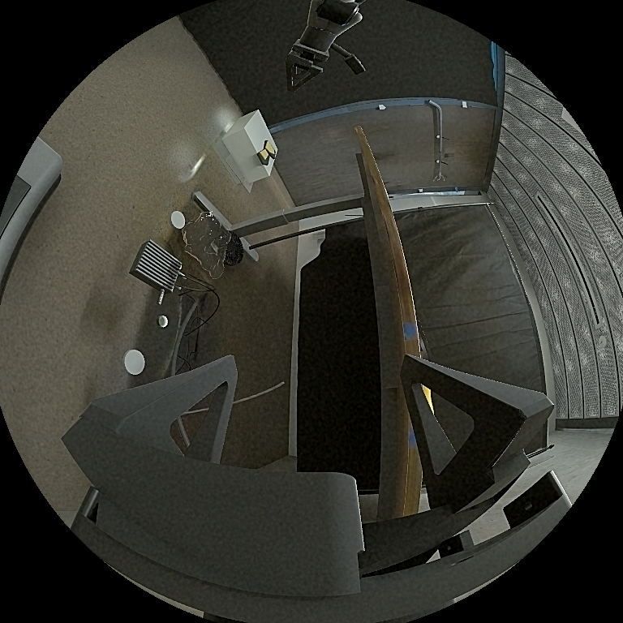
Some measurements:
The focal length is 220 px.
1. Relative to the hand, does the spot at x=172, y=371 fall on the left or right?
Left.
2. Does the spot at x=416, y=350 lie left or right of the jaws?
Right.
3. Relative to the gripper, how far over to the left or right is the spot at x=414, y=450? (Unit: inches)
Right 5.8 inches.
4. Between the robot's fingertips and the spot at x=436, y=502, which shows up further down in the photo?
The spot at x=436, y=502.
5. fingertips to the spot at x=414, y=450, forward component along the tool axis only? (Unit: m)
Approx. 0.069 metres.
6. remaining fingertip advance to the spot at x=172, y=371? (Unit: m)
Approx. 0.175 metres.
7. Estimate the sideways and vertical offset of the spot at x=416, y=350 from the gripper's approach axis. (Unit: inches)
Right 6.3 inches; down 4.4 inches.
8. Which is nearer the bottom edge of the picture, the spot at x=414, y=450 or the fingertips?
The spot at x=414, y=450.
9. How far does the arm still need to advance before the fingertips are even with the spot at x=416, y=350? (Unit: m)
Approx. 0.181 metres.
